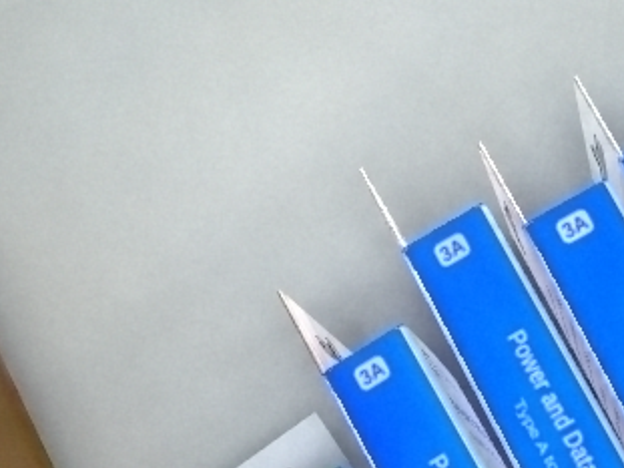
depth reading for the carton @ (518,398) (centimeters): 30.7
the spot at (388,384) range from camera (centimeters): 31.8
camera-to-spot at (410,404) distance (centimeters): 31.4
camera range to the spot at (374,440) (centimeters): 31.5
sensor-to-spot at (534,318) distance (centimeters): 31.1
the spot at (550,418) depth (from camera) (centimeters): 30.3
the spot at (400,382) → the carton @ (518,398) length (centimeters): 2.8
